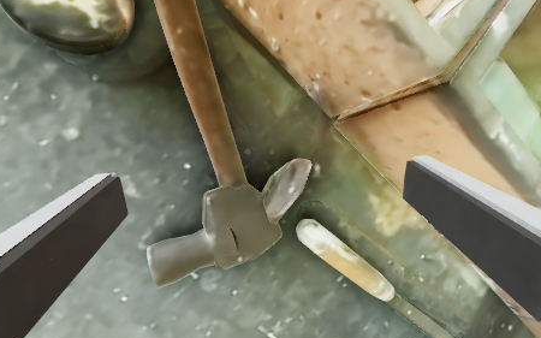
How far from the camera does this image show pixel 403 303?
0.769 ft

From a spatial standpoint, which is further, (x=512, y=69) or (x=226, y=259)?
(x=512, y=69)

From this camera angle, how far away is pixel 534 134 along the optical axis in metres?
0.192

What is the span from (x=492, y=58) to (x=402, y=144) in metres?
0.067

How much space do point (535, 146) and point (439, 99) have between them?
11.1 centimetres

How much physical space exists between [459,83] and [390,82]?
0.031m

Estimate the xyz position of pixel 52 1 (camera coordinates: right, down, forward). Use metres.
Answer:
(-0.123, -0.094, 0.159)

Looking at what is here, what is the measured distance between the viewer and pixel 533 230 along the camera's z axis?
48mm

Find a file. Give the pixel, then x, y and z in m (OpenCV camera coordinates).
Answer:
(333, 254), at (0.044, 0.060, 0.201)

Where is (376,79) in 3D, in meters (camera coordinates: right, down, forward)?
(0.058, -0.049, 0.155)

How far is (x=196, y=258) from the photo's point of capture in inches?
6.70

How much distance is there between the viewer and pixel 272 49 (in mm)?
207

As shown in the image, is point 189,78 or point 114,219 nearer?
point 114,219

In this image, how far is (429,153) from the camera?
177 mm

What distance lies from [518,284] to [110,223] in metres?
0.087

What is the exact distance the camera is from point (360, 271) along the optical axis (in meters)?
0.209

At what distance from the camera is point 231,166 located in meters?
0.176

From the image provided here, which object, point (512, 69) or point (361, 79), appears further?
point (512, 69)
